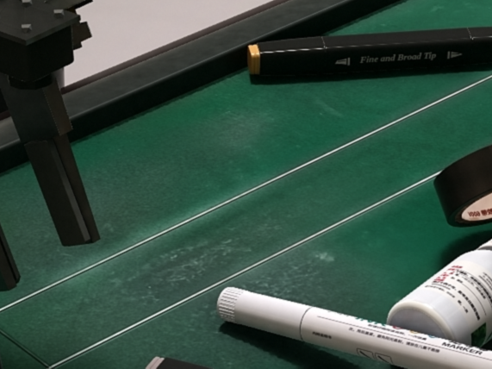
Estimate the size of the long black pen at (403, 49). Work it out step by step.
Real size ≈ 7.4 cm
Edge pixels: (325, 55), (472, 45)
Size in pixels = √((472 - 325)² + (55 - 45)²) = 147 px
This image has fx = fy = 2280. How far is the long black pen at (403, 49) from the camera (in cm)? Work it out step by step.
Distance = focal length × real size / size in pixels = 2280 × 7.4 / 147 = 114.8 cm
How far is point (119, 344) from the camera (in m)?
0.94
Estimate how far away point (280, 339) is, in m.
0.95
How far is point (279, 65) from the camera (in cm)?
112.5
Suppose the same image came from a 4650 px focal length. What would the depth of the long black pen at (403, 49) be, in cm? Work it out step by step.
Distance = focal length × real size / size in pixels = 4650 × 7.4 / 147 = 234.1 cm
